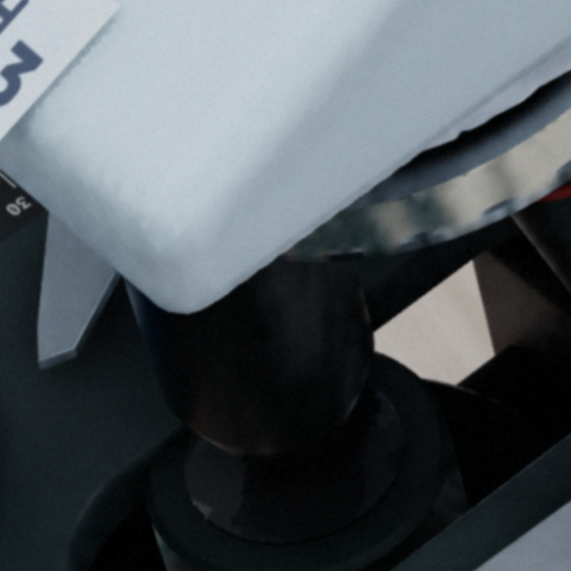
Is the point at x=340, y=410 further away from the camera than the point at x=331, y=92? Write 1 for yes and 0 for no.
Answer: 1
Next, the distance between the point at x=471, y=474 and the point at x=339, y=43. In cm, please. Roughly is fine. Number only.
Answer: 13
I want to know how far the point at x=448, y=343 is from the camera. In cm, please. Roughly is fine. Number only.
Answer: 74
